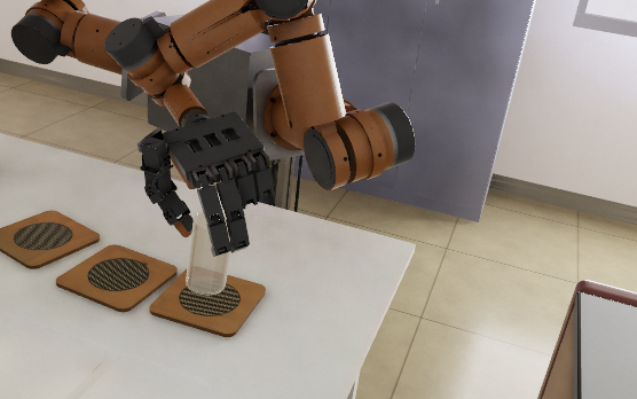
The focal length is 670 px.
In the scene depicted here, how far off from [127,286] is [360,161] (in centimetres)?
45.7

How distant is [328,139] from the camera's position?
1.191m

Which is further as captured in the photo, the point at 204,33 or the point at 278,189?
the point at 278,189

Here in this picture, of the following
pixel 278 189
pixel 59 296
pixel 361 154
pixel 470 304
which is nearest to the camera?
pixel 59 296

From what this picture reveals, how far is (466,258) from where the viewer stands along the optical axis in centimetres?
283.9

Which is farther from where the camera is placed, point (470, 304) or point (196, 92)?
point (470, 304)

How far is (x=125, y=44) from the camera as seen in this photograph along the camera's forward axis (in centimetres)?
108.0

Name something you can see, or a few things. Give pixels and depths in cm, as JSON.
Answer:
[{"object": "wooden coaster", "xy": [141, 276], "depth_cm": 114.4}]

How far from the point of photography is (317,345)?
1.044 m

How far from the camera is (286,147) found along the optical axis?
4.893ft

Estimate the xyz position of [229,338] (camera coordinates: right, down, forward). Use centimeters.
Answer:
(-13.7, 21.6, 103.6)

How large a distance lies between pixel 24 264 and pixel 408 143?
2.330 ft

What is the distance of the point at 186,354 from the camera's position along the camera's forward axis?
3.255 ft

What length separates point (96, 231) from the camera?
127.6 centimetres

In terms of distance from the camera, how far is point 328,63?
3.819 feet

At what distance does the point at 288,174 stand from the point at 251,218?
1.874 feet

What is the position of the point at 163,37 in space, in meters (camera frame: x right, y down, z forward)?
(-0.256, -0.267, 1.111)

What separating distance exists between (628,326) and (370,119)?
0.554 meters
